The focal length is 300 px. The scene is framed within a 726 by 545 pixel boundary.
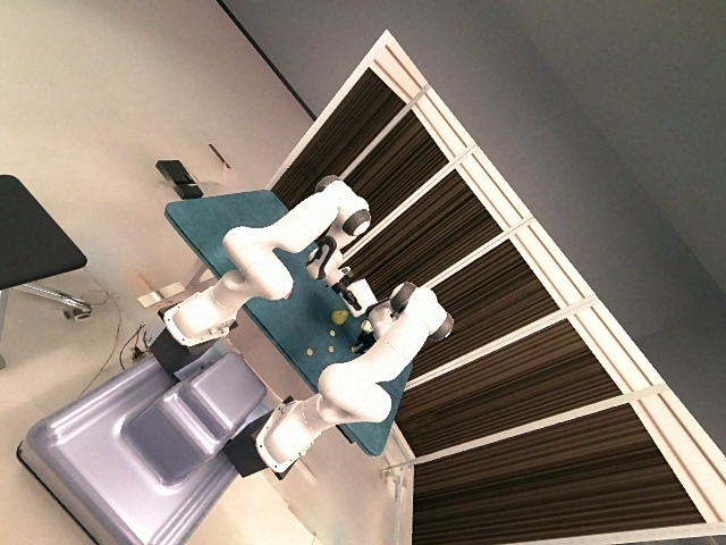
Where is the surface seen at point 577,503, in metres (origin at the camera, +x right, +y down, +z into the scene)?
(0.907, 0.974, 1.251)

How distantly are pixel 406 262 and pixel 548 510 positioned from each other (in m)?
1.415

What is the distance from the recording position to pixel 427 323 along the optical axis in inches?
35.69

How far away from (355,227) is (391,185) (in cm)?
115.7

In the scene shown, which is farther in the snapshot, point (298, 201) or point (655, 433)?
point (298, 201)

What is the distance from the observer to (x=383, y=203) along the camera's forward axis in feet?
6.568

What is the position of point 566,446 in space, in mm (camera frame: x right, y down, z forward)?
(976, 834, 1421)

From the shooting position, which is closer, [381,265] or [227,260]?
[227,260]

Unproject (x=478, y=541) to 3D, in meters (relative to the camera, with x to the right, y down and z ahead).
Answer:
(0.552, 1.286, 1.422)

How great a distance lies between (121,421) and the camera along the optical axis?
102.9 centimetres

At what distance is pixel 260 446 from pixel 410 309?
0.646 m

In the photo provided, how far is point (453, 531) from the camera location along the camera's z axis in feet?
5.018

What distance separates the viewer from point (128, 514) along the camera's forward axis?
92.4 cm

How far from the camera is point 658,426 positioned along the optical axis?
48.44 inches

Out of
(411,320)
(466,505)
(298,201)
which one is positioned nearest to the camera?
(411,320)

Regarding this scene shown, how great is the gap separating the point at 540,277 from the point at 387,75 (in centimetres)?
134.8

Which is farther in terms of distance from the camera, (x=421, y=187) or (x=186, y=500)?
(x=421, y=187)

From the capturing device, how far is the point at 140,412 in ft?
3.508

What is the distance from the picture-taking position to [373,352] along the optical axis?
863 millimetres

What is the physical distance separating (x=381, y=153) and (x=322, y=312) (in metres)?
1.188

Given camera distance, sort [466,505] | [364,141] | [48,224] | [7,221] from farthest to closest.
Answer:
[364,141]
[466,505]
[48,224]
[7,221]

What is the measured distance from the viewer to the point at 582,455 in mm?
1352

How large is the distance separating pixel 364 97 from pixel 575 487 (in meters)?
2.134
